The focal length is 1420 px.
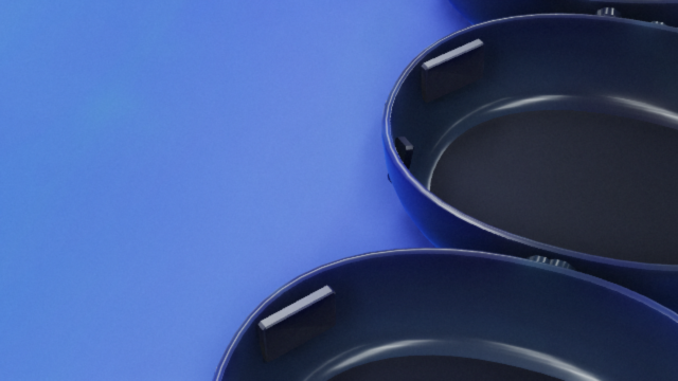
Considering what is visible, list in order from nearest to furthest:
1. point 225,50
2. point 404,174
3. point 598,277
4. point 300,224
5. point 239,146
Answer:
1. point 598,277
2. point 404,174
3. point 300,224
4. point 239,146
5. point 225,50

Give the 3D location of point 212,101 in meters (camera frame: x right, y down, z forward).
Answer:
(-0.031, -0.022, 0.344)

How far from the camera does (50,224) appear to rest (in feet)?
1.039

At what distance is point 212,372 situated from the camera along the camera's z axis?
0.283 meters

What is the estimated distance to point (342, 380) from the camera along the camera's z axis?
0.276 metres

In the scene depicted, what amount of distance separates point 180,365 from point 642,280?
9.2cm

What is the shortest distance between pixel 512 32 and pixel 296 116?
55 millimetres

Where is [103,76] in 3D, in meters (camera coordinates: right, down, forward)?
(-0.059, -0.028, 0.354)

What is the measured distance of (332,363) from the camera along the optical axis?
278mm

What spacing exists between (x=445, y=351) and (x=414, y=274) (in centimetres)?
1.8

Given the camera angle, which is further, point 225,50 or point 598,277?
point 225,50

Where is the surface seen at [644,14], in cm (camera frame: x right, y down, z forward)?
(7.0, -4.0, 32.5)

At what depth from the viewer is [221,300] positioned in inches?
11.68

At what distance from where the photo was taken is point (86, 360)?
11.31 inches

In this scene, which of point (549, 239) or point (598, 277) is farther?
point (549, 239)

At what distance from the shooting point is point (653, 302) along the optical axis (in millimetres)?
259

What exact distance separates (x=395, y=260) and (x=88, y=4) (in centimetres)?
14.6

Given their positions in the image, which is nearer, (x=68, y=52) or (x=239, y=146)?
(x=239, y=146)

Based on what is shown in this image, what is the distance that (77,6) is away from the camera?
37.8 centimetres

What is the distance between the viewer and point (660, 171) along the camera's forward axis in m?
0.313

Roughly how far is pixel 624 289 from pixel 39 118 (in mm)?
155

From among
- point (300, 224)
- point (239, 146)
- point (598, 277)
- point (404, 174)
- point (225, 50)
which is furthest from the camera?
point (225, 50)

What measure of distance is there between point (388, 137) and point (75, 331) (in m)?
0.076
